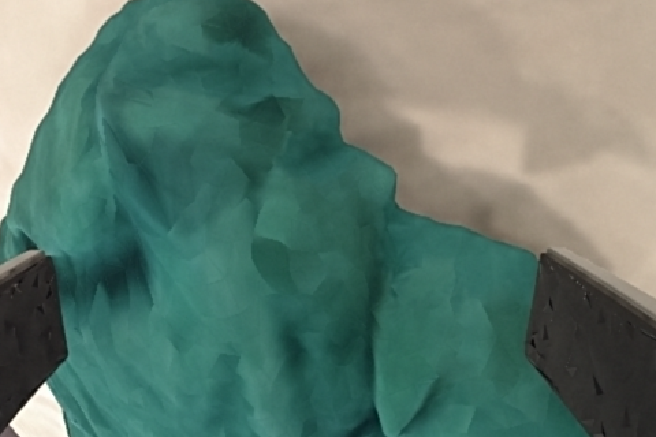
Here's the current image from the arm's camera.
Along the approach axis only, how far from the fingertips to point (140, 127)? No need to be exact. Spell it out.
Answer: Five centimetres
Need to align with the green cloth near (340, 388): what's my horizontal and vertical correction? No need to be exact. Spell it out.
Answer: One centimetre to the right; five centimetres down
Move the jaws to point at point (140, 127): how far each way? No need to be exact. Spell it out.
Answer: Four centimetres to the left; three centimetres up
